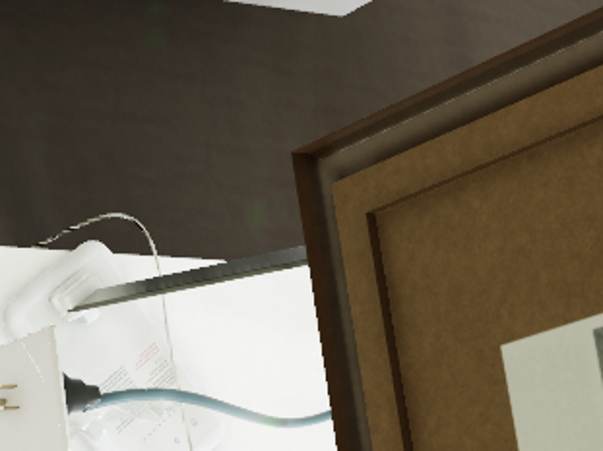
Operator: Is the wall outlet @ <47, 422> or is the surface at <115, 188> the farther one from the camera?
(1) the wall outlet @ <47, 422>
(2) the surface at <115, 188>
Robot: 2
Operator: Is it more than 200 cm from the camera to the blue grey power cable @ <94, 419>?
(1) Yes
(2) No
Robot: 2
Operator: How far apart are the blue grey power cable @ <94, 419> and the wall outlet @ <47, 422> in real space, point to point?
(1) 24 cm
(2) 49 cm
(3) 11 cm
Robot: 3
Operator: What depth does the camera see the surface at <39, 450> at?
(1) 103 cm
(2) 65 cm
Robot: 1
Operator: In this picture, how far from the camera is the surface at <0, 219>?
(1) 154 cm
(2) 105 cm
(3) 72 cm
(4) 225 cm
Robot: 4
Operator: Is the camera more than 120 cm away from the surface at <175, 210>?
(1) No
(2) Yes
Robot: 2
